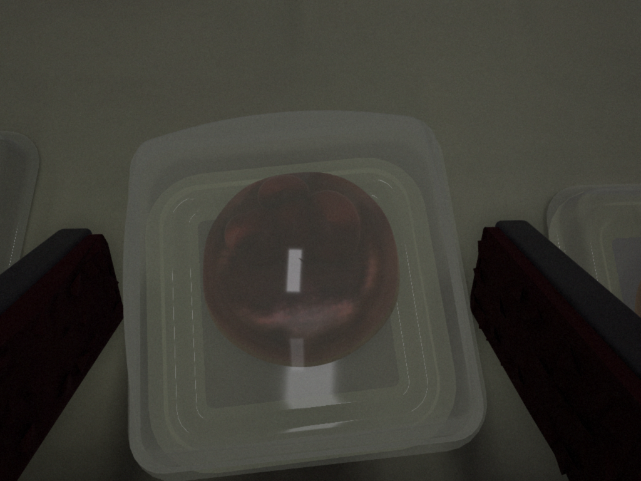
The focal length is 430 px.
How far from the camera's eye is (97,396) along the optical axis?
0.319ft

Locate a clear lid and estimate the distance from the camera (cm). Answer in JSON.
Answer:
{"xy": [270, 354], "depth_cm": 5.7}

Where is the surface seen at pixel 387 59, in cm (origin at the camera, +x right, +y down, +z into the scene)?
(1.9, -5.1, 11.9)

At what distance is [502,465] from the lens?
0.312 ft

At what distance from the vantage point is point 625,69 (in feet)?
0.392

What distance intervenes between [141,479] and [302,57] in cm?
11.2

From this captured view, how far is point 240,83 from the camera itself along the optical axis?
117 millimetres

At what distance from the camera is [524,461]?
0.313ft

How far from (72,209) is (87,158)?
1.4 cm

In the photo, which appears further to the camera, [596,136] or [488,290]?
[596,136]

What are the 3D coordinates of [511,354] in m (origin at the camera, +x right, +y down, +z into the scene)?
(0.027, 0.016, 0.061)

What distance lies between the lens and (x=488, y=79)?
11.8 centimetres

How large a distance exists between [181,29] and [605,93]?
12.0cm

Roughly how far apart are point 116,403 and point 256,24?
0.106 meters

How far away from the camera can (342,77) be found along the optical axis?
11.8 centimetres

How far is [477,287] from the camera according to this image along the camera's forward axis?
72 mm

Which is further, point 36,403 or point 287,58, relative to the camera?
point 287,58
